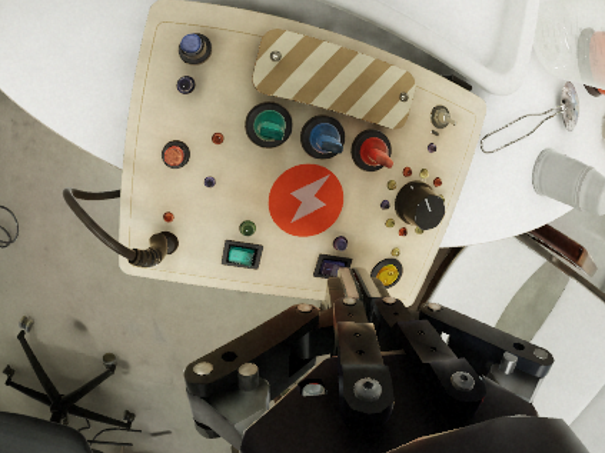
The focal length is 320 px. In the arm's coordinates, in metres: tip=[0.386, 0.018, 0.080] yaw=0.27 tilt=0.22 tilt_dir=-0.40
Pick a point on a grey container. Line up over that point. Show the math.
Grey container: at (557, 175)
Spot straight below the gripper: (341, 271)
Offset right in the image ≈ 0.190 m
Offset up in the image ≈ 0.064 m
Image right, in the arm's axes = (cos(yaw), sin(yaw)) = (cos(0.27), sin(0.27)) = (0.964, 0.267)
Image up, in the arm's axes = (-sin(yaw), cos(yaw)) = (-0.267, 0.964)
Move = offset right * image right + offset up * image up = 0.190 * (0.964, 0.267) + 0.064 * (-0.267, 0.964) = (0.166, 0.112) m
New position = tip + move = (0.386, 0.018) + (0.166, 0.112) = (0.552, 0.130) m
Distance to move = sqrt(0.166^2 + 0.112^2) = 0.200 m
Lined up before moving (within 0.02 m)? 0.200 >= 0.02, so no
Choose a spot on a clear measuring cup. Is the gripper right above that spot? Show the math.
Clear measuring cup: at (561, 39)
Spot straight below the gripper: (341, 271)
Offset right in the image ≈ 0.159 m
Offset up in the image ≈ 0.167 m
Image right, in the arm's axes = (cos(yaw), sin(yaw)) = (cos(0.27), sin(0.27)) = (0.964, 0.267)
Image up, in the arm's axes = (-sin(yaw), cos(yaw)) = (-0.267, 0.964)
Move = offset right * image right + offset up * image up = 0.159 * (0.964, 0.267) + 0.167 * (-0.267, 0.964) = (0.109, 0.203) m
New position = tip + move = (0.386, 0.018) + (0.109, 0.203) = (0.495, 0.221) m
Distance to move = sqrt(0.109^2 + 0.203^2) = 0.230 m
Lined up (within 0.02 m)? 0.230 >= 0.02, so no
